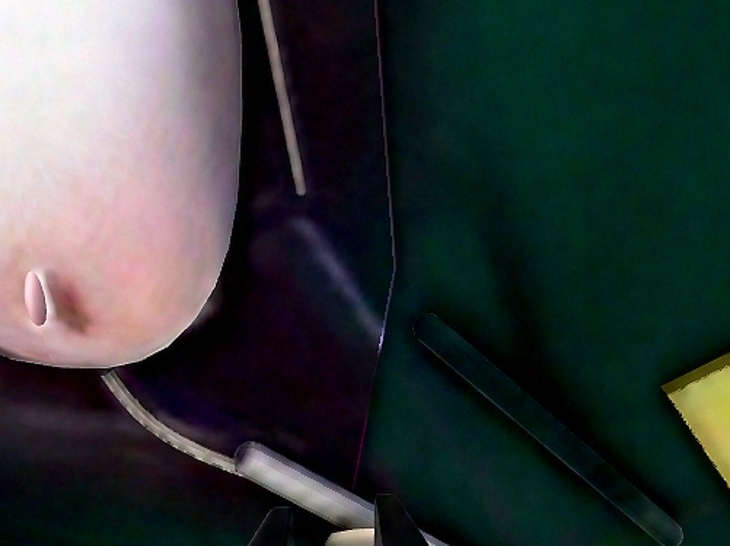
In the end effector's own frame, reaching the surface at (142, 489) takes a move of 0.048 m to the left, 0.044 m down and 0.058 m forward.
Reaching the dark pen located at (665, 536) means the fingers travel 0.083 m to the right, 0.053 m down and 0.054 m forward.
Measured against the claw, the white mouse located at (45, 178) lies left.
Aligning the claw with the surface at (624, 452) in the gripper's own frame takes 0.073 m to the right and 0.034 m down.
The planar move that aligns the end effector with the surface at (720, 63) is 0.079 m to the right and 0.063 m up.
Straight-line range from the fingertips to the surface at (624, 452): 0.101 m.
